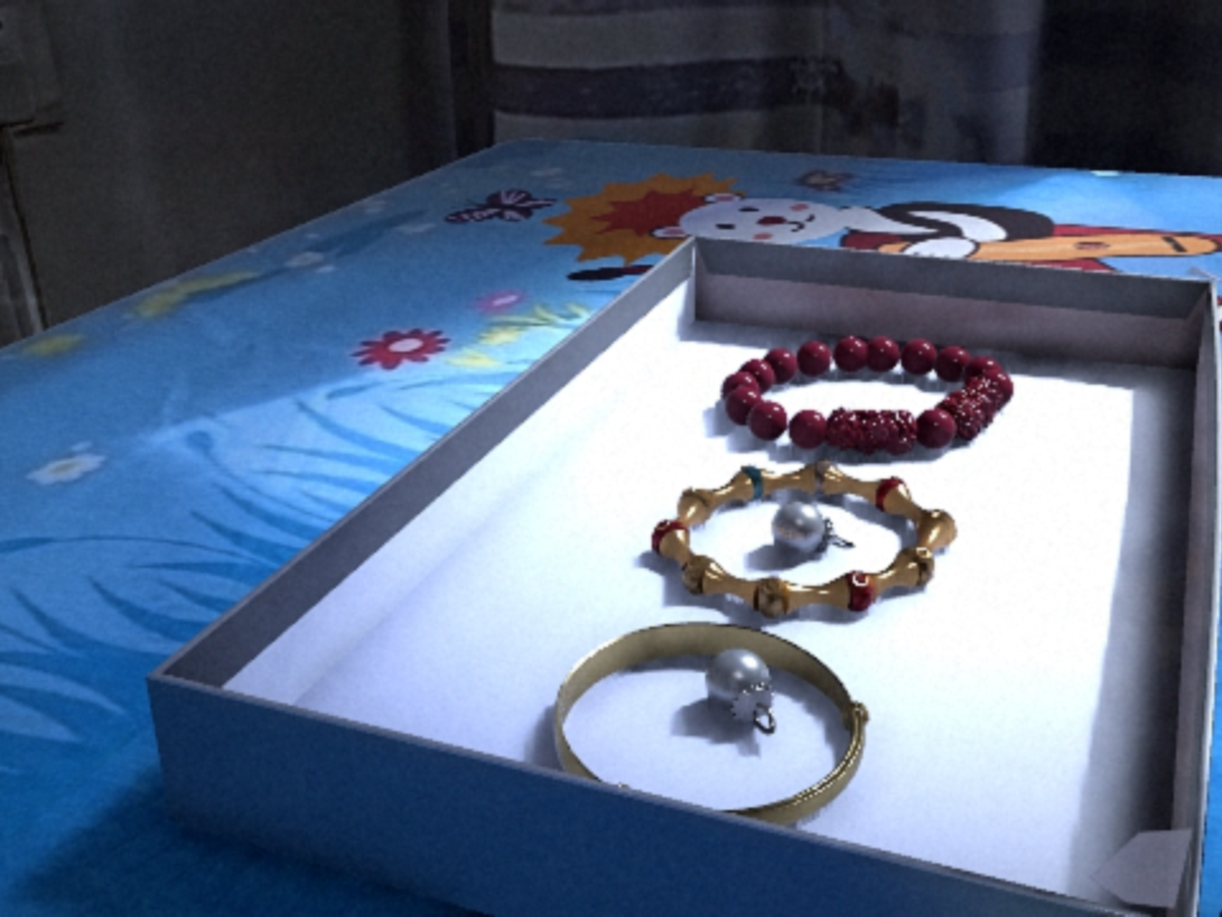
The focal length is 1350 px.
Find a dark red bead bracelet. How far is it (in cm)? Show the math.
Location: (777, 368)
Opposite edges: (721, 396), (1012, 396)
Apparent span = 1012 − 721 = 291 px
Actual span ≈ 8.9 cm
Distance = focal length × actual span ÷ apparent span = 1350 × 8.9 ÷ 291 = 41.3 cm
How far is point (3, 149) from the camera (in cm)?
84.7
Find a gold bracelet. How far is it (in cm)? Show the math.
Location: (701, 510)
Opposite edges: (651, 547), (956, 529)
Apparent span = √((956 − 651)² + (547 − 529)²) = 306 px
Actual span ≈ 7.6 cm
Distance = focal length × actual span ÷ apparent span = 1350 × 7.6 ÷ 306 = 33.5 cm
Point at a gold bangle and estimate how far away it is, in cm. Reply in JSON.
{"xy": [701, 640], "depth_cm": 29.9}
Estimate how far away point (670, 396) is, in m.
0.439
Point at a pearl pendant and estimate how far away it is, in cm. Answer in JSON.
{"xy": [798, 528], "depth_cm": 33.4}
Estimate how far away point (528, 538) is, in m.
0.355
